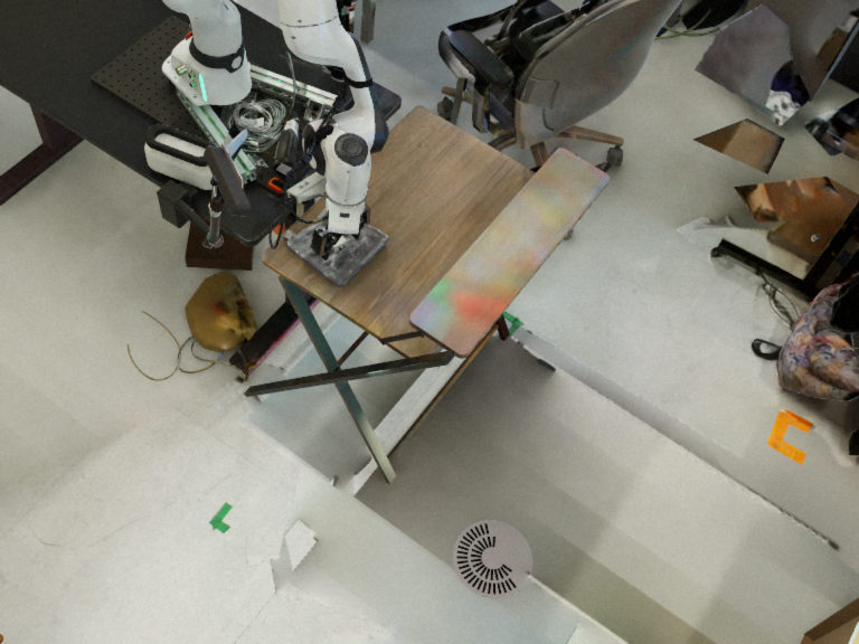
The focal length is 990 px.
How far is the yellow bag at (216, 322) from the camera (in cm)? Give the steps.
Real size: about 21.4 cm
Opposite edges: (186, 318), (256, 329)
Size in the image = sqrt((256 - 186)^2 + (329 - 318)^2) = 71 px
Distance from the camera = focal length * real size / size in the image = 990 * 21.4 / 71 = 298.4 cm
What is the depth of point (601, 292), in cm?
316.6
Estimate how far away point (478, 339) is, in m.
2.038
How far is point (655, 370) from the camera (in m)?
3.030
